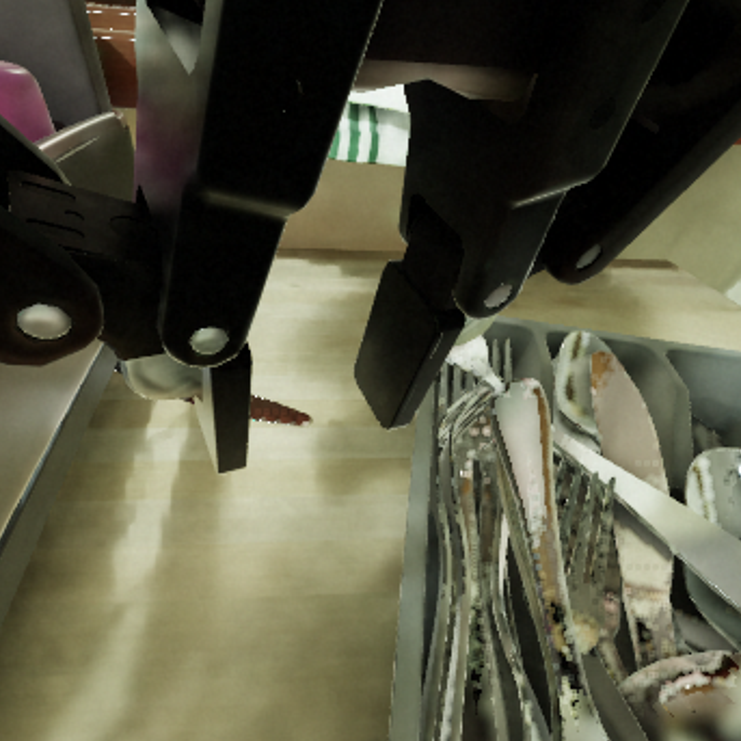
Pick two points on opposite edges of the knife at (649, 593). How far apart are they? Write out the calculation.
True size ≈ 4.9 cm
Opposite edges: (640, 521), (659, 660)
Size in pixels = √((659 - 640)² + (660 - 521)²) = 140 px
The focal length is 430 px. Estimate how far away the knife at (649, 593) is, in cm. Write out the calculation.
Depth = focal length × true size / size in pixels = 430 × 4.9 / 140 = 15.1 cm
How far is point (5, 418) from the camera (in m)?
0.11
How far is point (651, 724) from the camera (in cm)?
11.3
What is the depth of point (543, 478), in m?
0.15
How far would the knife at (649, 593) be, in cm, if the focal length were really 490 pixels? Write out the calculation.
Depth = focal length × true size / size in pixels = 490 × 4.9 / 140 = 17.1 cm
